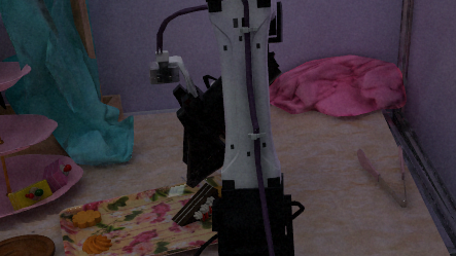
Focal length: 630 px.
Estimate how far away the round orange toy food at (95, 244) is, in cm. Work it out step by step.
True size ≈ 4.1 cm
Edges: (83, 244), (112, 244)
Size in the image = 112 − 83 = 29 px
Distance = focal length × true size / size in the image = 630 × 4.1 / 29 = 89.1 cm
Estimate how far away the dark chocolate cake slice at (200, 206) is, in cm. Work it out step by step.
True size ≈ 7.6 cm
Edges: (183, 226), (217, 189)
Size in the image = √((217 − 183)² + (226 − 189)²) = 50 px
Distance = focal length × true size / size in the image = 630 × 7.6 / 50 = 95.8 cm
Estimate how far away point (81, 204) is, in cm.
105.1
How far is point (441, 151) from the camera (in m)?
1.120
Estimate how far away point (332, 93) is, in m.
1.296
